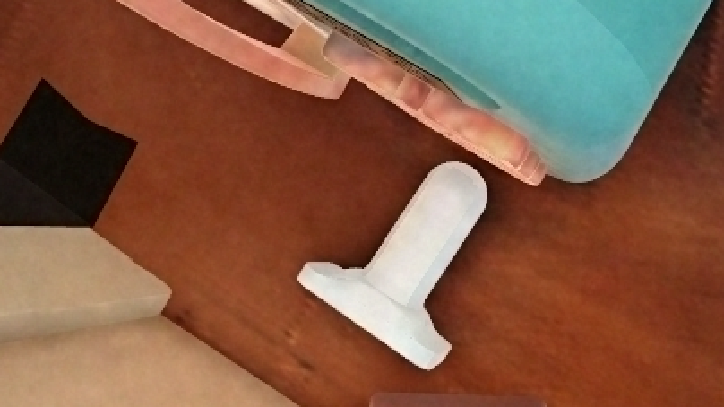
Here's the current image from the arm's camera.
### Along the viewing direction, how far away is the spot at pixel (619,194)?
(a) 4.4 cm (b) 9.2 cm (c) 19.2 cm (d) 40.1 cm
c

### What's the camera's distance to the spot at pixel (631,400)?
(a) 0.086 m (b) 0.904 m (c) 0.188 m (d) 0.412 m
c

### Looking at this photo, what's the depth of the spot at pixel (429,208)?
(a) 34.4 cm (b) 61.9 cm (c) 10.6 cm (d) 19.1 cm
d

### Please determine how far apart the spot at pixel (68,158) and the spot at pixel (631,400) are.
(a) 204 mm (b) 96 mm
a

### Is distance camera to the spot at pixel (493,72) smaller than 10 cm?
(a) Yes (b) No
a

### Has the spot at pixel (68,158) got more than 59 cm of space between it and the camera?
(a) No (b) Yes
a

